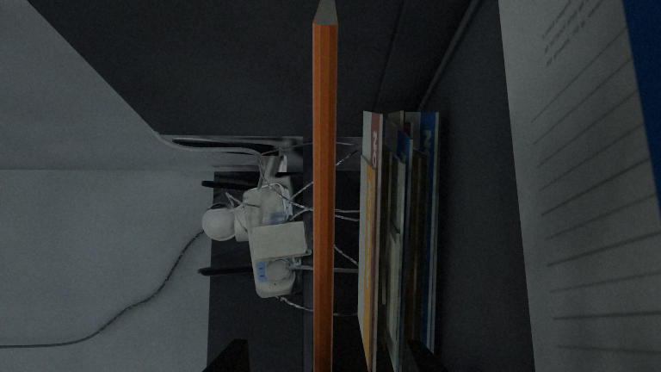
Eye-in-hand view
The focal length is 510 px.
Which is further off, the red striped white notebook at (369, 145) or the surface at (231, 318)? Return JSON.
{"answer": "surface at (231, 318)"}
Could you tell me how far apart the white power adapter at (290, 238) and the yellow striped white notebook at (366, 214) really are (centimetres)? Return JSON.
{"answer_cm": 26.0}
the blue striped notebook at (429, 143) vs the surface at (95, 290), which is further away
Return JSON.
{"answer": "surface at (95, 290)"}
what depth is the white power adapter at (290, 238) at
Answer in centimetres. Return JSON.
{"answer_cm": 76.5}
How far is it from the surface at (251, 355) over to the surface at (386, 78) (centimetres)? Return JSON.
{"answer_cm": 70.3}
